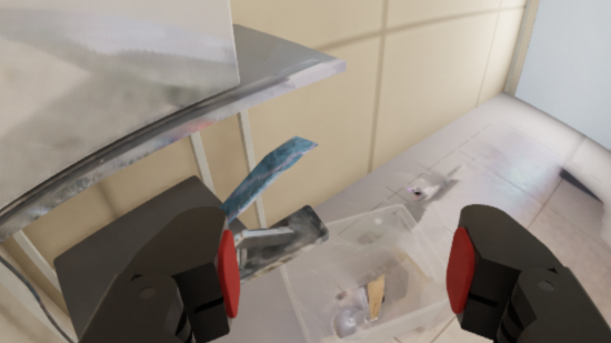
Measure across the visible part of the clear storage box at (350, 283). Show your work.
Physical size ≈ 53.3 cm
Endpoints: (292, 305), (436, 251)
Size in pixels = √((436 − 292)² + (305 − 251)²) = 154 px
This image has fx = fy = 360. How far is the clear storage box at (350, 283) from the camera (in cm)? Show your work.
Distance from the camera = focal length × physical size / size in pixels = 360 × 53.3 / 154 = 124.6 cm
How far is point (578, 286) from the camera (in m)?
0.105
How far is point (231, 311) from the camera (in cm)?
14.1
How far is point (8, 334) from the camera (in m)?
0.490
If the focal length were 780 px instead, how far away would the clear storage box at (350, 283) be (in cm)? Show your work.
Distance from the camera = focal length × physical size / size in pixels = 780 × 53.3 / 154 = 270.0 cm
